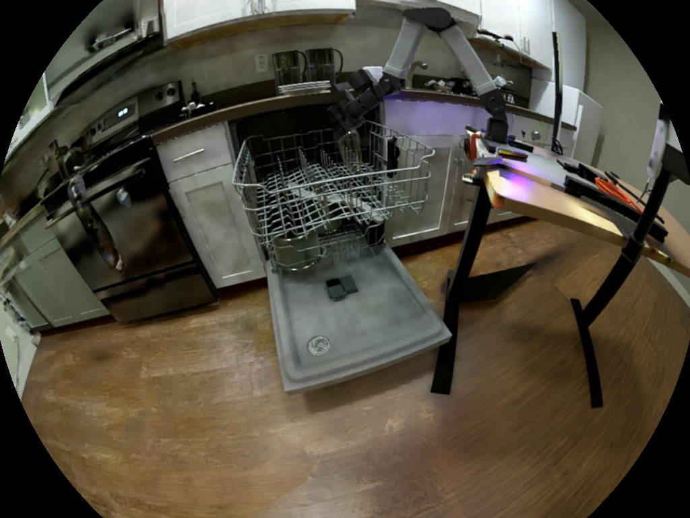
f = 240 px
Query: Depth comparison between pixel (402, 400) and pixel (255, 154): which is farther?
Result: pixel (255, 154)
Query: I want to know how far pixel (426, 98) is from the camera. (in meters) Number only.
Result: 0.835
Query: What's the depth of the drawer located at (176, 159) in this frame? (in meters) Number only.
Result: 0.696
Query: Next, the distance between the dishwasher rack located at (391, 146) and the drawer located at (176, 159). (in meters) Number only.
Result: 0.778
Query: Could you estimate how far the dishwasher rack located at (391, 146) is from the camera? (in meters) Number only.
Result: 0.749
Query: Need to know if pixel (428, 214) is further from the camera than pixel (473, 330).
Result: yes
